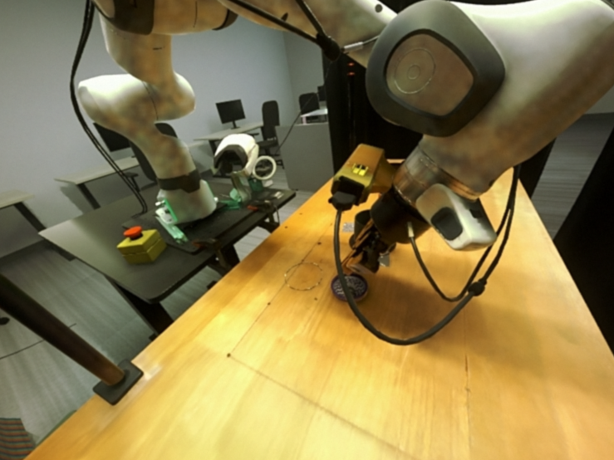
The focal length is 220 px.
Estimate depth: the white vr headset at (232, 149). Roughly is fine. Answer: 29 inches.
Between the white vr headset at (232, 149) and the spot at pixel (304, 212), how far is it? Roughly is fine. Answer: 13 inches.
How far is it from the spot at pixel (392, 451) over to the spot at pixel (286, 398)? Roughly is fine. Answer: 5 inches.
Depth estimate for the spot at pixel (395, 230), please. Roughly is fine. Answer: 11 inches.
What's the range from the camera to the spot at pixel (304, 212)? Roughly is fine. Answer: 27 inches.
is the spot at pixel (202, 285) behind the spot at pixel (392, 451) depth-wise Answer: Yes.
